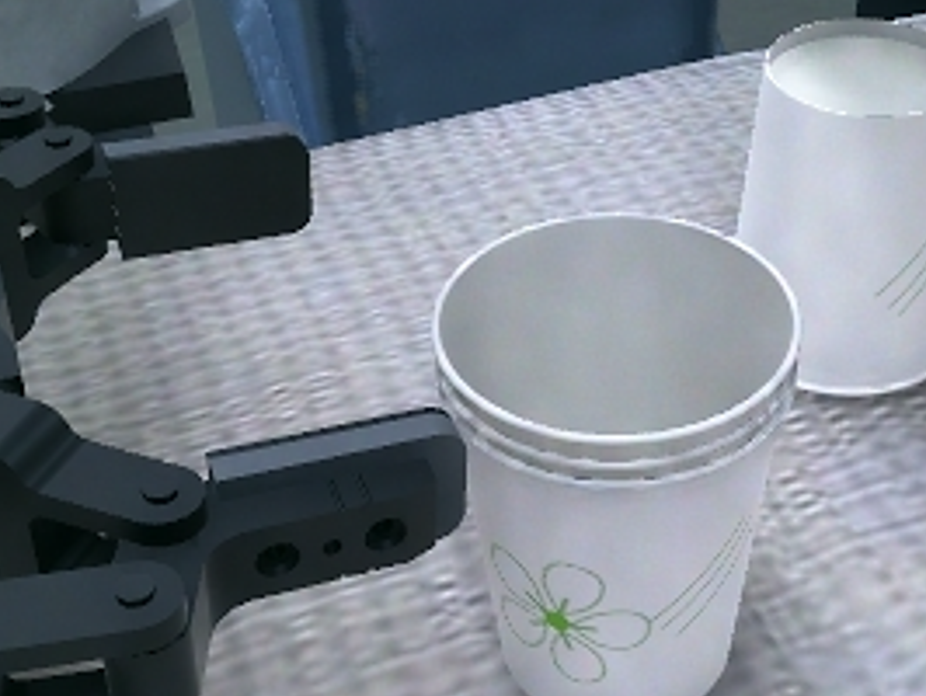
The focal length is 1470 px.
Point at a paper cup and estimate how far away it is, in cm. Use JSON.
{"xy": [666, 381], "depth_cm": 32.6}
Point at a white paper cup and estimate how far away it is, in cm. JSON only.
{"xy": [663, 551], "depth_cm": 27.9}
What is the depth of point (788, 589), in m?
0.35
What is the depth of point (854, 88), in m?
0.38
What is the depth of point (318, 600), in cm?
35.3
